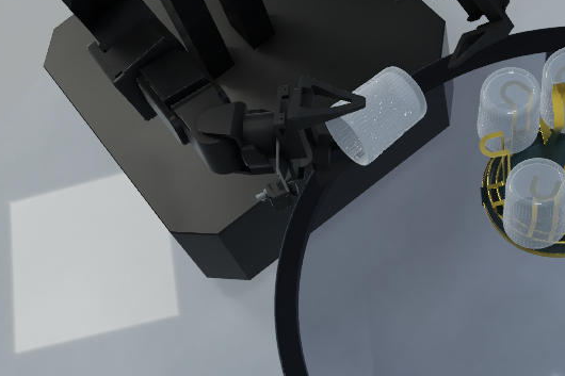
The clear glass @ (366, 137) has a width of seven centimetres.
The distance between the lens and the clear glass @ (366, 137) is one hundred five centimetres.
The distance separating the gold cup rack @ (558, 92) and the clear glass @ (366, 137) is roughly twenty-six centimetres.
